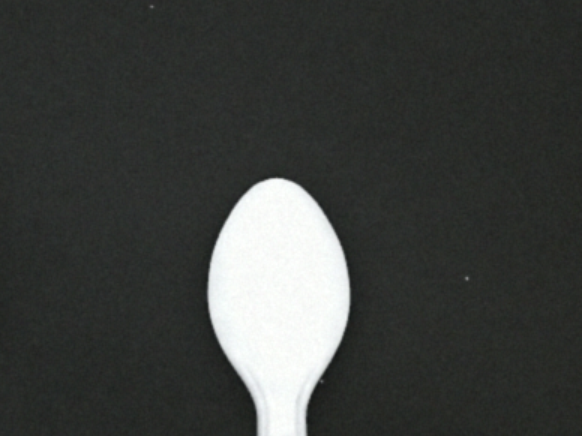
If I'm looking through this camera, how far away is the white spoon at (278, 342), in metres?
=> 0.212 metres
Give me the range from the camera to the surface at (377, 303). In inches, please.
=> 8.9 inches
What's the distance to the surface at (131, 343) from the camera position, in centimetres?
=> 22.1 centimetres
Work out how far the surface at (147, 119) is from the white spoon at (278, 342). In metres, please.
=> 0.069 metres
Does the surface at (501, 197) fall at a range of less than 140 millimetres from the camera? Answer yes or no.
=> No
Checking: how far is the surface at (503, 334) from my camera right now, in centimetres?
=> 22.4 centimetres
